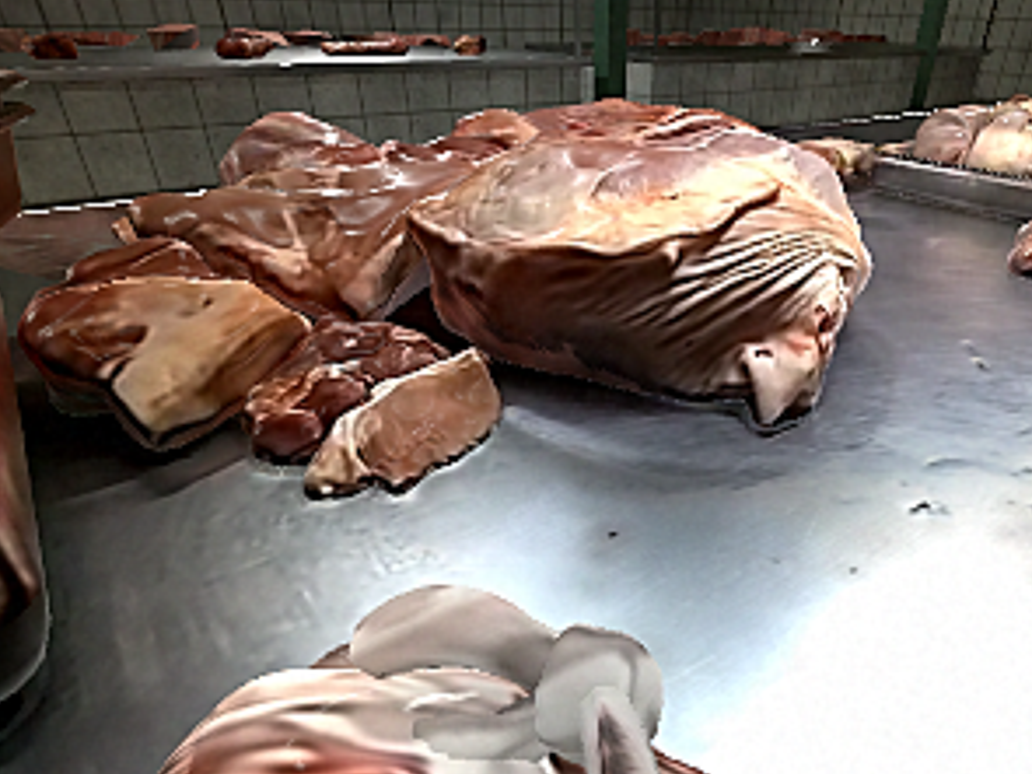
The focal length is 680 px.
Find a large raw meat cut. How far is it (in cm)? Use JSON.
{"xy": [631, 211], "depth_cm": 36.8}
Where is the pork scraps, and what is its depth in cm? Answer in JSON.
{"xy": [281, 429], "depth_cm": 34.4}
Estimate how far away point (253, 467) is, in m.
0.348
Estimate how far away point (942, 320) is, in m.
0.540
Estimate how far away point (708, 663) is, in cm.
25.0
